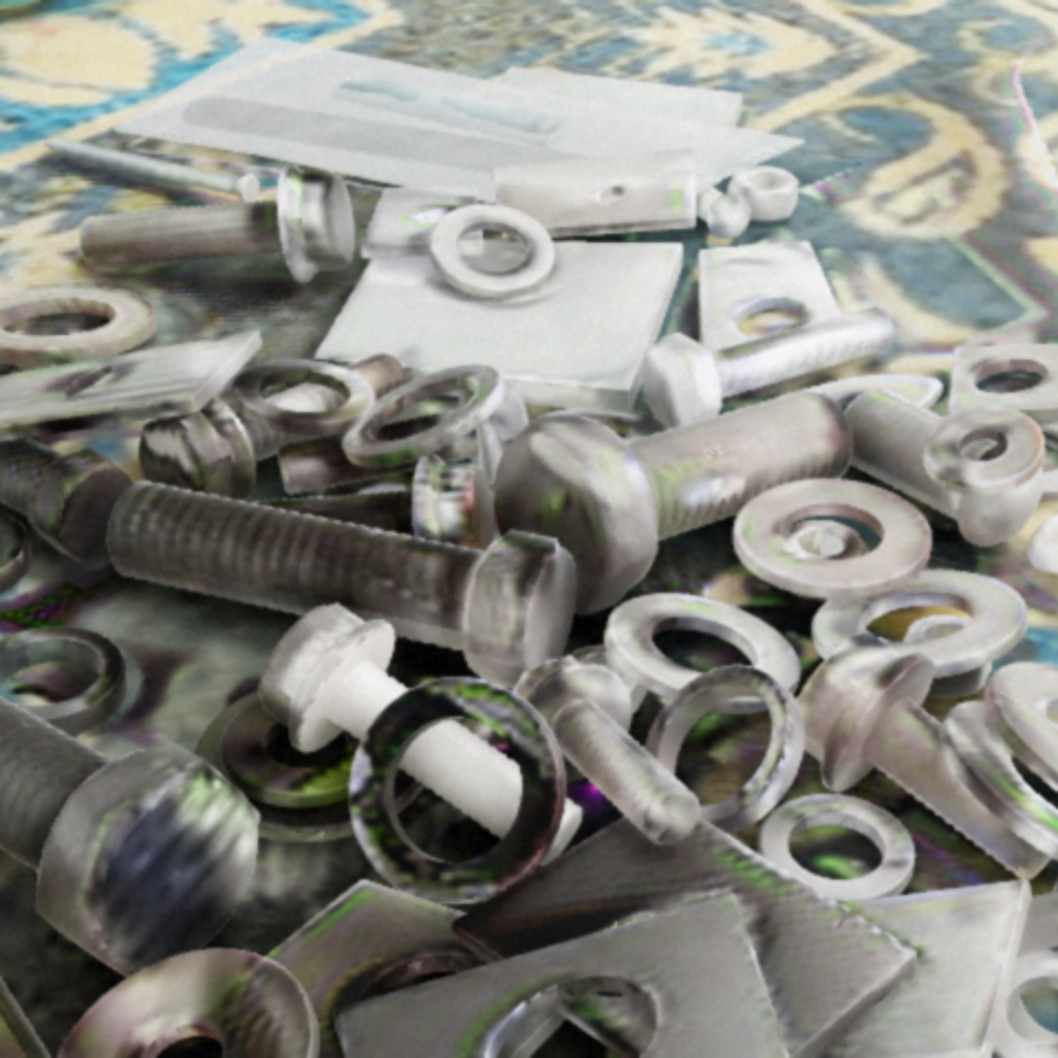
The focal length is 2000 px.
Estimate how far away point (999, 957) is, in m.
0.17
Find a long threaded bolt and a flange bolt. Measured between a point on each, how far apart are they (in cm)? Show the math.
Long threaded bolt: at (292, 571), depth ≈ 20.4 cm
Flange bolt: at (585, 691), depth ≈ 18.9 cm
Difference in the image plane ≈ 3.2 cm
Depth difference = 20.4 − 18.9 = 1.5 cm
Total distance = √(difference in the image plane² + depth difference²) = √(3.2² + 1.5²) = 3.5 cm
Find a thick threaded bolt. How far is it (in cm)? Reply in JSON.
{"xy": [175, 884], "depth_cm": 16.6}
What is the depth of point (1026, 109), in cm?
34.1
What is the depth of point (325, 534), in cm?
20.5
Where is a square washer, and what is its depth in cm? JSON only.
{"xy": [728, 999], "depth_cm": 15.8}
